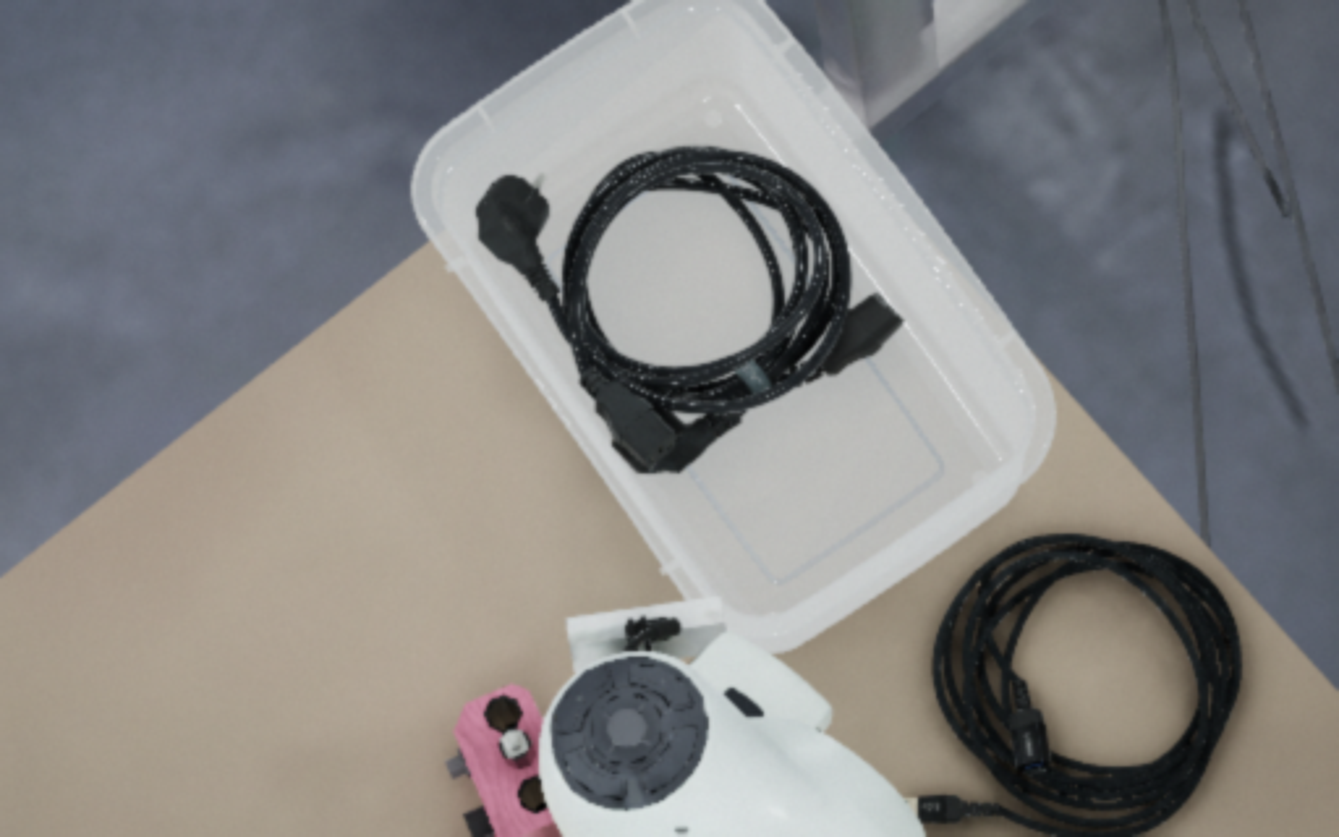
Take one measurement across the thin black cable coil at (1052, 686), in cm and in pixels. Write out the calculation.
True size ≈ 15.6 cm
Opposite edges: (931, 664), (1228, 719)
Apparent size = sqrt((1228 - 931)^2 + (719 - 664)^2) = 302 px
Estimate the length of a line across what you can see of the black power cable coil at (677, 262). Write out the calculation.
True size ≈ 16.0 cm
Opposite edges: (565, 338), (804, 178)
Apparent size = sqrt((804 - 565)^2 + (338 - 178)^2) = 288 px
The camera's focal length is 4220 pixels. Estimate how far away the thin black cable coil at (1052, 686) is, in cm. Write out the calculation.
Depth = focal length * true size / apparent size = 4220 * 15.6 / 302 = 218.0 cm
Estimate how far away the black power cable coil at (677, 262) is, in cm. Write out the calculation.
Depth = focal length * true size / apparent size = 4220 * 16.0 / 288 = 234.4 cm
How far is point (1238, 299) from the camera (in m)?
3.165
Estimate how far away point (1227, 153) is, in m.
3.200
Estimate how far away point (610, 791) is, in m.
1.767
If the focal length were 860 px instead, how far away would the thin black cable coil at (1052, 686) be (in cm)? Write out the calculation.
Depth = focal length * true size / apparent size = 860 * 15.6 / 302 = 44.4 cm
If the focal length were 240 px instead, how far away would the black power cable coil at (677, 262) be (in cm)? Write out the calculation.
Depth = focal length * true size / apparent size = 240 * 16.0 / 288 = 13.3 cm
